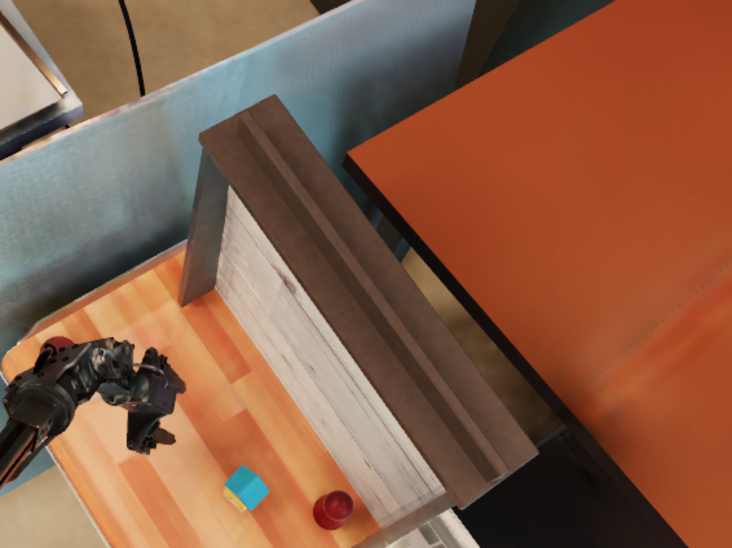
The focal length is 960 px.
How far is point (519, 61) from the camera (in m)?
1.057
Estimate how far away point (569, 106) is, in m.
1.047
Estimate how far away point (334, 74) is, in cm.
114.3
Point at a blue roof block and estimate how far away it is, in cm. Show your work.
Pixel: (248, 484)
Edge pixels: (234, 473), (261, 500)
Apparent size = sqrt((261 - 234)**2 + (500 - 473)**2) = 38 px
Actual size ~ 3.9 cm
Distance = focal length * actual size / apparent size = 960 * 3.9 / 38 = 98.5 cm
